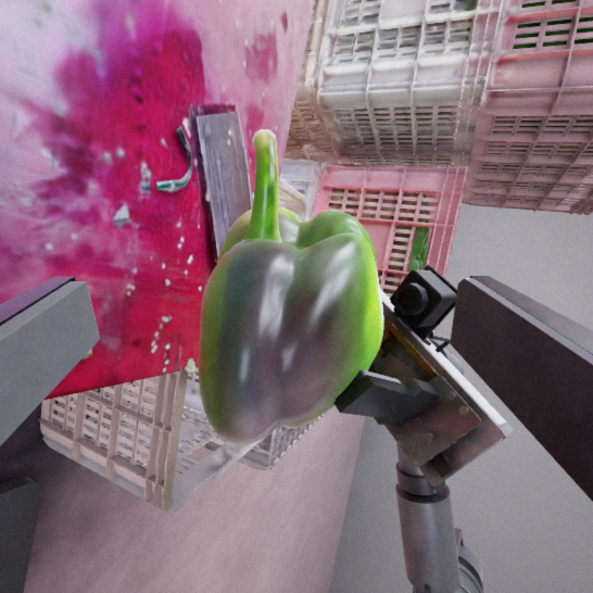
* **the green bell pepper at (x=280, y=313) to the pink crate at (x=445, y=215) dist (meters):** 0.675
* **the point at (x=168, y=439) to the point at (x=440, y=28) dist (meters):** 0.768
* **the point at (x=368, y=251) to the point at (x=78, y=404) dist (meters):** 0.585
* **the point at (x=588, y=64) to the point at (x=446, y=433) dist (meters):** 0.628
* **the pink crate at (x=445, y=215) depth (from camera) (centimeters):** 68.1
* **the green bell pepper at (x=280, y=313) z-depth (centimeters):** 9.2
